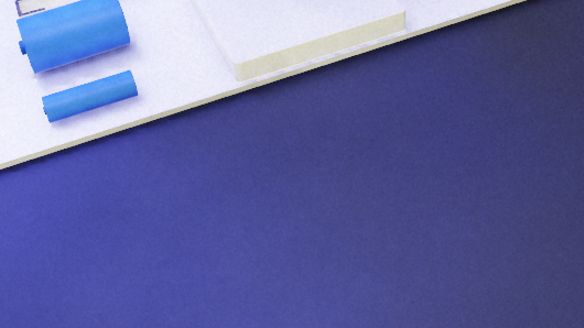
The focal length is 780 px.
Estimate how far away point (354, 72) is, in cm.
44.0
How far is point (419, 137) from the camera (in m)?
0.396
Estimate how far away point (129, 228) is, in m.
0.367
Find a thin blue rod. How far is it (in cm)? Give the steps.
Position in the image: (64, 100)
Edges: (44, 110), (135, 81)
Size in the image = √((135 − 44)² + (110 − 81)²) = 96 px
Real size ≈ 5.0 cm
Depth = focal length × real size ÷ size in the image = 780 × 5.0 ÷ 96 = 40.6 cm
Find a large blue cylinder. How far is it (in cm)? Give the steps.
Position in the image: (51, 45)
Edges: (19, 48), (124, 16)
Size in the image = √((124 − 19)² + (48 − 16)²) = 110 px
Real size ≈ 6.2 cm
Depth = focal length × real size ÷ size in the image = 780 × 6.2 ÷ 110 = 44.0 cm
